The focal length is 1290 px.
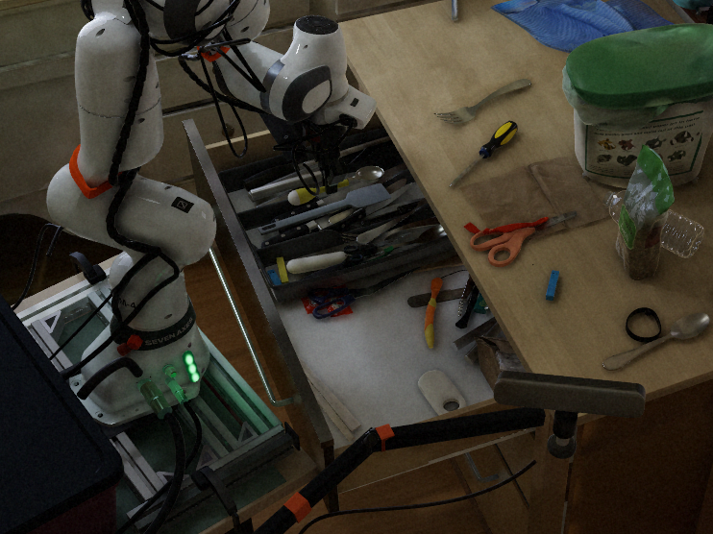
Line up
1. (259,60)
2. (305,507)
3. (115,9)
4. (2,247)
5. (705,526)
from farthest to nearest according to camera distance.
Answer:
(2,247) → (705,526) → (259,60) → (115,9) → (305,507)

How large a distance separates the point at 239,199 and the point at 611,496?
89.7cm

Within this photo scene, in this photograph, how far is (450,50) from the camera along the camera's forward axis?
2.509 m

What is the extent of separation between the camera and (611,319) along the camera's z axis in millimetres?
2004

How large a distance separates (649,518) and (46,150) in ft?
5.161

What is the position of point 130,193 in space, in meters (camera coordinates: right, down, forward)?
(-0.316, -0.102, 1.845)

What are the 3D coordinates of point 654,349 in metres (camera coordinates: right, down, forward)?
(0.459, 0.126, 1.958)

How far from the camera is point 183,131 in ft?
10.089

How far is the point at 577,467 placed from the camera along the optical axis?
212.8cm

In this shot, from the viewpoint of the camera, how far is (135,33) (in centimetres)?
170.8

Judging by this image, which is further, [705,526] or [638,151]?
[705,526]

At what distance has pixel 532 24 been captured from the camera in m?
2.555

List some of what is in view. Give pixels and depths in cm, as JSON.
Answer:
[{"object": "white bin", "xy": [647, 84], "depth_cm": 206.7}, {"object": "food packet", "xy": [654, 188], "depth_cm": 195.2}, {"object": "grey spatula", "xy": [376, 190], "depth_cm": 247.4}, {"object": "brown paper", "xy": [510, 202], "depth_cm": 219.5}]

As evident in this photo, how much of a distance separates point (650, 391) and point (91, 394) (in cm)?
86.9

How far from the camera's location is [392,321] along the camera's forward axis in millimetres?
2277

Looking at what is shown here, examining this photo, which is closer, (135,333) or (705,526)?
(135,333)

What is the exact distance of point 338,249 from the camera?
2.398 meters

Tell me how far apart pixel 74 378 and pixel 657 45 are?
1.089 meters
